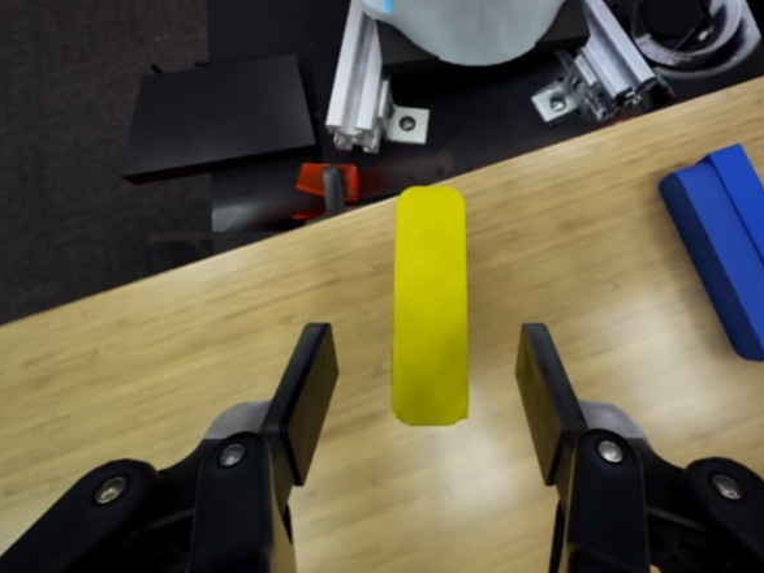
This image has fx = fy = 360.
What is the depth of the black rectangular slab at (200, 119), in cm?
33.0
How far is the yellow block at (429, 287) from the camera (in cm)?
13.7
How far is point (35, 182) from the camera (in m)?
1.094
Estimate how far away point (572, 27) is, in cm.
28.9
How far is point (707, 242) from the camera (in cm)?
21.6
